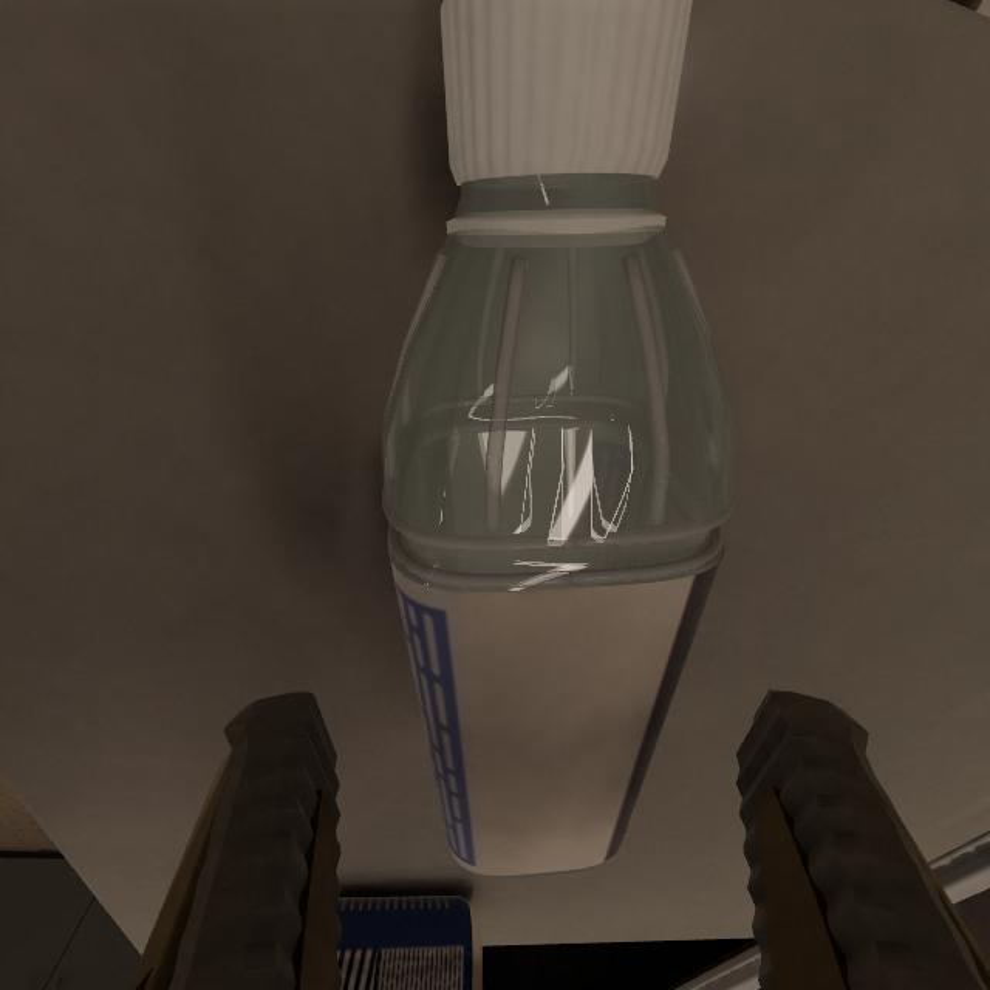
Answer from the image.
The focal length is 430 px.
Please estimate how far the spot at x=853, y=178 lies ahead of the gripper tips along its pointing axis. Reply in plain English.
The approach depth from the fingertips to the spot at x=853, y=178 is about 4.5 cm.
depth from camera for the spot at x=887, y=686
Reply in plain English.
The distance from the camera to the spot at x=887, y=686 is 19.3 cm.
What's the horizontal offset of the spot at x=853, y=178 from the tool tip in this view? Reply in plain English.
To line the gripper up with the spot at x=853, y=178, it needs to move 6.4 cm to the right.
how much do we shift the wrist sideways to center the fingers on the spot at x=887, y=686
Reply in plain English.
The side offset from the fingertips to the spot at x=887, y=686 works out to 16.8 cm to the right.
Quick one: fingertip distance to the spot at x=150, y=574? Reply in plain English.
The gap from the gripper tips to the spot at x=150, y=574 is around 12.2 cm.
